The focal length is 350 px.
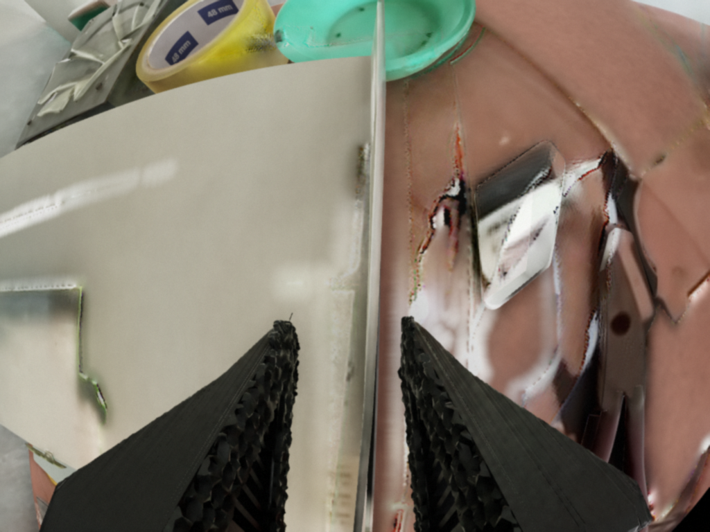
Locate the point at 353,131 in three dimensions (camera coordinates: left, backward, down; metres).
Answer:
(0.001, -0.137, -0.056)

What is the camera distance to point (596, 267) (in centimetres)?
13.4

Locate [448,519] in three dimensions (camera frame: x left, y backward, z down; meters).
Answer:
(-0.020, -0.057, 0.053)

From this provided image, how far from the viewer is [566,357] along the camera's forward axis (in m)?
0.129

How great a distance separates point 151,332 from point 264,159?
94 millimetres

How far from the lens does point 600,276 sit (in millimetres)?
130

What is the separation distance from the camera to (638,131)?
0.141 metres

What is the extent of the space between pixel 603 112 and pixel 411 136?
0.117 meters

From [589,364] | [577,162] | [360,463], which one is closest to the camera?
[360,463]

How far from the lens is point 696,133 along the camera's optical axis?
0.130 m

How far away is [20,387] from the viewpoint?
14.8 centimetres

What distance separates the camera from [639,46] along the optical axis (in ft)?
0.497

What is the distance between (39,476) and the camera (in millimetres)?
190

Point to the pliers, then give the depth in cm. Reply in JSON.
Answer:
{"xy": [626, 359], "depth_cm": 11.3}

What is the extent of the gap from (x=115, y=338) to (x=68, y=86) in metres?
0.264

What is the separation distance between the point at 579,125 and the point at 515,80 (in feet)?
0.149

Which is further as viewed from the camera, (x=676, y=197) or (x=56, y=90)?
(x=56, y=90)

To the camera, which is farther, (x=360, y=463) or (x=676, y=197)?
(x=676, y=197)
